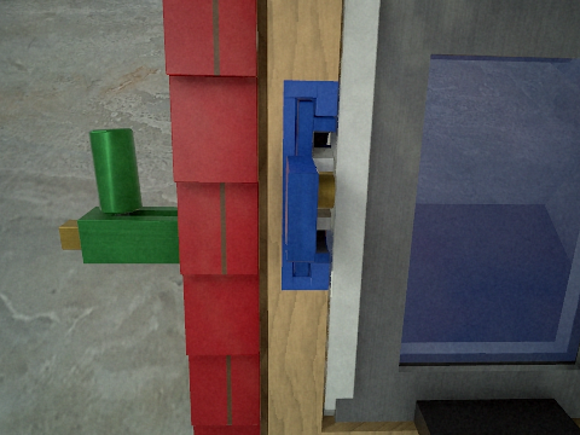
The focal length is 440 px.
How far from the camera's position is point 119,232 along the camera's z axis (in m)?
0.158

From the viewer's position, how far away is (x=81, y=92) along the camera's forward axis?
0.380 meters

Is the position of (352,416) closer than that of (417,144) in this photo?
No

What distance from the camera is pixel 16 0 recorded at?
46.4cm

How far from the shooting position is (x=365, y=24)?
10.9cm

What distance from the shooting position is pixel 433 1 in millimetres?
110

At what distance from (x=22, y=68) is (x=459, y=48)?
411mm

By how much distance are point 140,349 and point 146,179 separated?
0.129 metres

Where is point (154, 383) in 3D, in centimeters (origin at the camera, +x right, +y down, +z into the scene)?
(-7.3, 9.0, 23.8)

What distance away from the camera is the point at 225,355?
154mm

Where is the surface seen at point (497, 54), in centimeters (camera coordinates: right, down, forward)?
(5.5, -4.3, 11.4)

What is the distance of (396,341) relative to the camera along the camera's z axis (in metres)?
0.139

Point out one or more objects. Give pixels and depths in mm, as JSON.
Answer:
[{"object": "green cylinder", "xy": [121, 163], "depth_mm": 156}, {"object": "blue bracket", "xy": [302, 189], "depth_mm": 99}]

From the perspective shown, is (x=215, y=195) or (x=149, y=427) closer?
(x=215, y=195)

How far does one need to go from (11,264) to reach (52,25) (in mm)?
277

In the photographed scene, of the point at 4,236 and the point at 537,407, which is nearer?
the point at 537,407

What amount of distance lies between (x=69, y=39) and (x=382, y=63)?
413 millimetres

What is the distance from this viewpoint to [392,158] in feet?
0.399
